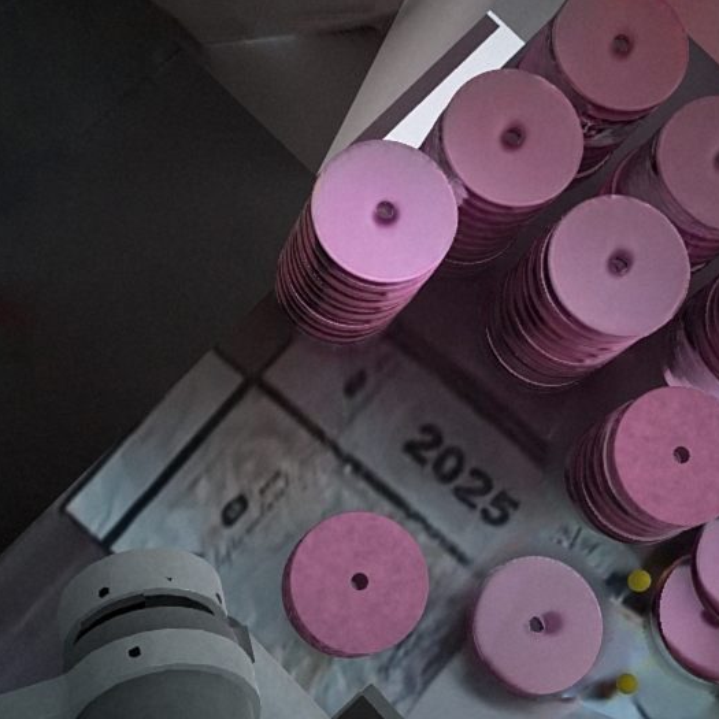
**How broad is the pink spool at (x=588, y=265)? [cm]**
roughly 8.7 centimetres

